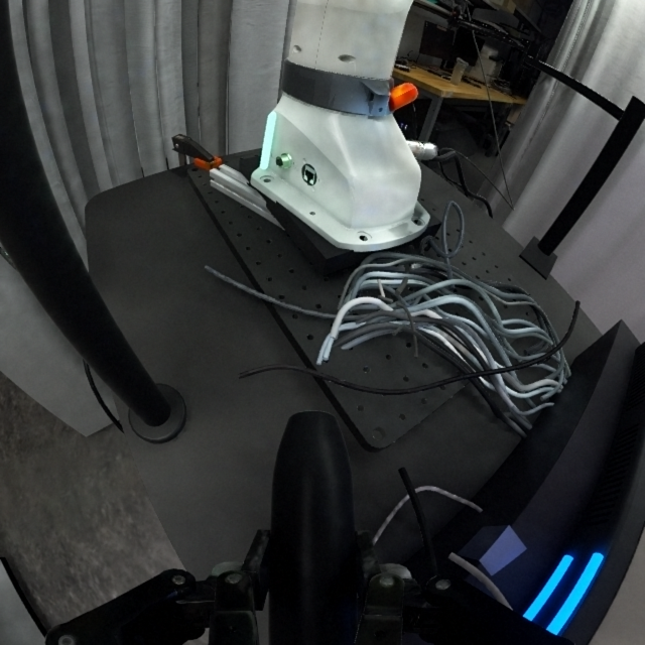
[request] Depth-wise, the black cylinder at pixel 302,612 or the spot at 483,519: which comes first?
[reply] The black cylinder at pixel 302,612.
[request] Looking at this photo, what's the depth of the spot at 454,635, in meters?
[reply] 0.065 meters.
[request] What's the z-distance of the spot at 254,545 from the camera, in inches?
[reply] 4.3 inches.
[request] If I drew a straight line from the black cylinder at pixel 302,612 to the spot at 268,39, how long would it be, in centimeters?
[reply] 100.1 centimeters.
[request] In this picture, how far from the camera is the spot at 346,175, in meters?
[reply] 0.266 meters.
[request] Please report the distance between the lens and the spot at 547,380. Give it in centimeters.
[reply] 27.5 centimeters.
